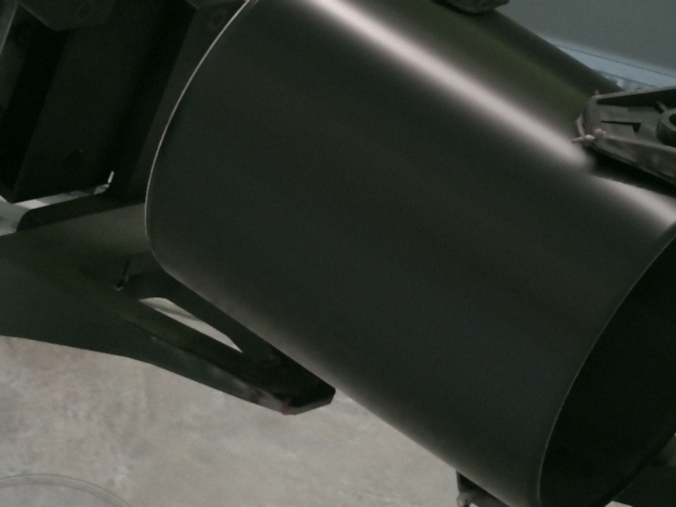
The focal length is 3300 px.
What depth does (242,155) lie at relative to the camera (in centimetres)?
62.6

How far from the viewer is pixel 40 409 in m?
1.09

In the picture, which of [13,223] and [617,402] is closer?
[617,402]

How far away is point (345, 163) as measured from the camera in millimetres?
617

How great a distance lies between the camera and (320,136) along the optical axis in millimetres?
620

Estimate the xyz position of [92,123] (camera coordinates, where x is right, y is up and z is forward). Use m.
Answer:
(-0.053, 0.028, 0.717)

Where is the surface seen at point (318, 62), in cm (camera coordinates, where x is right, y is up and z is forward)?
(-0.4, 3.6, 62.5)

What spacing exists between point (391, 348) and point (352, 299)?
1.2 centimetres

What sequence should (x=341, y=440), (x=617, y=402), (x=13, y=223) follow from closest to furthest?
(x=617, y=402)
(x=341, y=440)
(x=13, y=223)

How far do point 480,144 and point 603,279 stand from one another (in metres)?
0.04

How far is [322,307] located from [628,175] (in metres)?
0.06

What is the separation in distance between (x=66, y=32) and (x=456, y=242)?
0.469 ft

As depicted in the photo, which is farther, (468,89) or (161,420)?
(161,420)

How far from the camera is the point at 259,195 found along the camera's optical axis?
0.62m

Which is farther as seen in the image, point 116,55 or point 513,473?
point 116,55

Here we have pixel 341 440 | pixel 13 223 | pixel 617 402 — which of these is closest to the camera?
pixel 617 402

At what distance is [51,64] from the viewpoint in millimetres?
718

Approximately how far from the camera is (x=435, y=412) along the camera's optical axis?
619 millimetres

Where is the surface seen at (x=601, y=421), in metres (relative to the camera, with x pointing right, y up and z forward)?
(0.054, -0.034, 0.668)

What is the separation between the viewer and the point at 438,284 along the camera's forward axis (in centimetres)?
60.8

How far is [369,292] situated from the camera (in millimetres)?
616

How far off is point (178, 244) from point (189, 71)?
0.09 meters

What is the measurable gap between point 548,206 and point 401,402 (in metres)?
0.05
